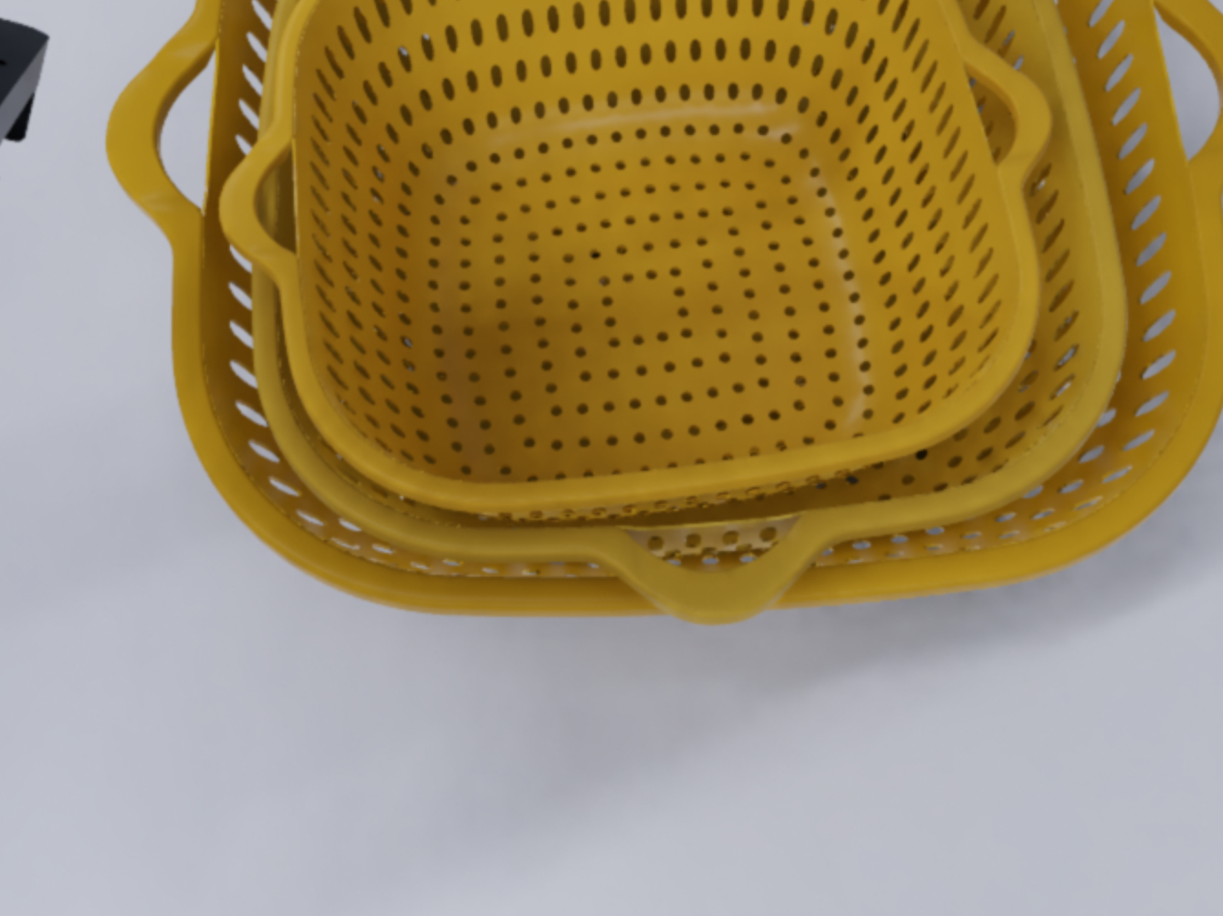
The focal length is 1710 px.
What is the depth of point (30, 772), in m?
0.35
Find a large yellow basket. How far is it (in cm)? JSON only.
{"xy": [1134, 502], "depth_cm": 29.2}
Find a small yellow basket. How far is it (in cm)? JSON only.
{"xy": [543, 502], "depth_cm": 28.6}
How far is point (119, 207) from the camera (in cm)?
40.9
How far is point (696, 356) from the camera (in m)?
0.37
